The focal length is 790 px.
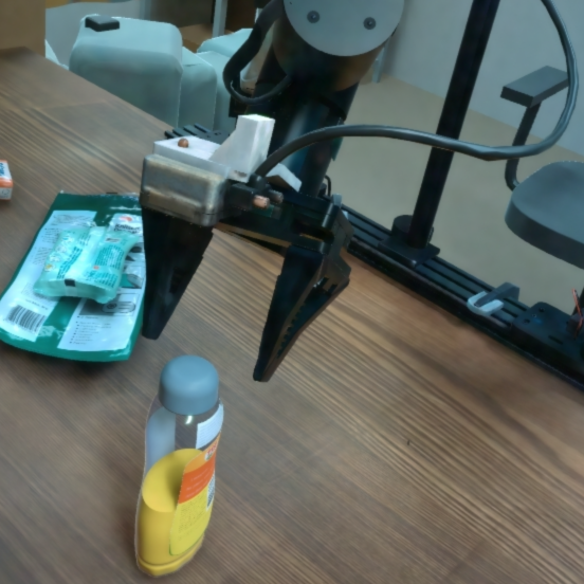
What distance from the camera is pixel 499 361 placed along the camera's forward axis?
79.5 centimetres

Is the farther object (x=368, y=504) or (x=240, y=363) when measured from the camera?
(x=240, y=363)

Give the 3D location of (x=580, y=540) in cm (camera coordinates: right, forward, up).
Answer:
(22.4, 61.6, -19.3)

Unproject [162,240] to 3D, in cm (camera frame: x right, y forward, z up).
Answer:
(-7.3, 44.1, 2.9)

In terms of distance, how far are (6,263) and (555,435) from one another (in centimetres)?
55.8

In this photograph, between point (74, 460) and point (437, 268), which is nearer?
point (74, 460)

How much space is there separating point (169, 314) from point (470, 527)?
30.1 cm

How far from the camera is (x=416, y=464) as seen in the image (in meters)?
0.656

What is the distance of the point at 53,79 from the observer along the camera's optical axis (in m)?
1.223

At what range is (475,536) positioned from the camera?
0.602 metres

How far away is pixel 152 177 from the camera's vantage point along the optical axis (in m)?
0.372

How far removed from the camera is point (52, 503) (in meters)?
0.566

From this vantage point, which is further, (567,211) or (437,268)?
(567,211)

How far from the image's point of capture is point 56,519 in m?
0.554

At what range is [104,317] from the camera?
0.727m

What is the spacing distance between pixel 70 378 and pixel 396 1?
1.446ft

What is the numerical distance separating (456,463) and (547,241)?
1.113 meters
